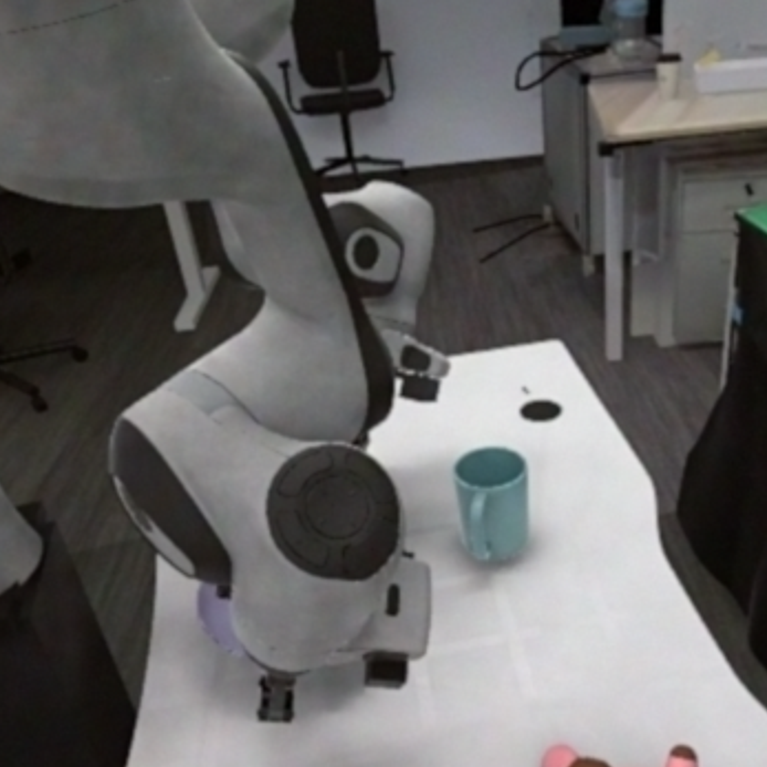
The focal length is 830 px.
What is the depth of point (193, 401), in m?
0.448
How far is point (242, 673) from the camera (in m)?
0.762
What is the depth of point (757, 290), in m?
1.401
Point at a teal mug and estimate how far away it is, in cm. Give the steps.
Location: (482, 520)
Edges: (489, 446), (494, 558)
Size in pixels = √((494 - 489)² + (558 - 446)²) = 112 px
Actual size ≈ 11.7 cm
Depth = focal length × actual size / size in pixels = 830 × 11.7 / 112 = 86.7 cm
